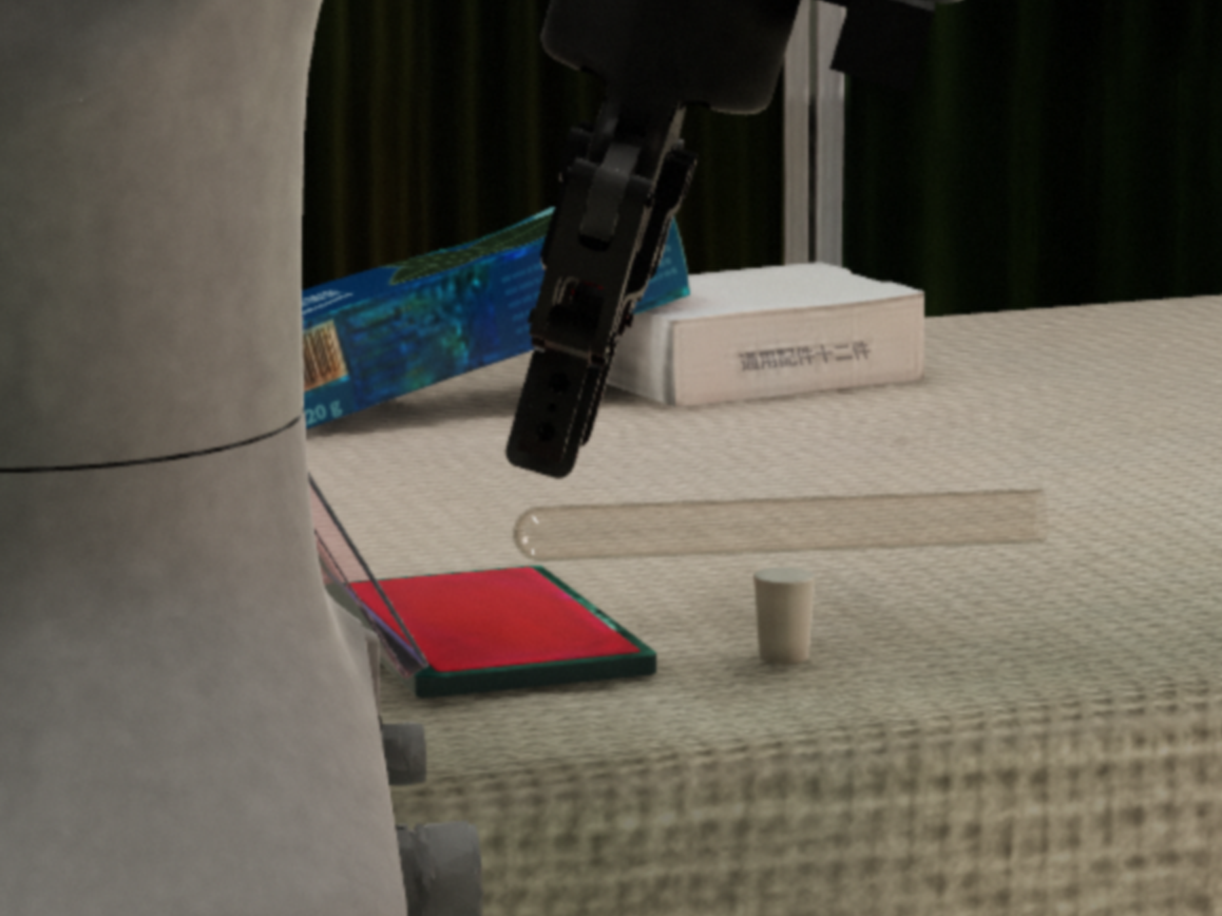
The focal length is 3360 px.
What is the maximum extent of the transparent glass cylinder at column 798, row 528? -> 0.6 feet
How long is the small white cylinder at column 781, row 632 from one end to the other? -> 0.1 feet
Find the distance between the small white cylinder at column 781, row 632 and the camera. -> 3.5 feet
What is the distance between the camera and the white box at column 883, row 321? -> 5.0 feet
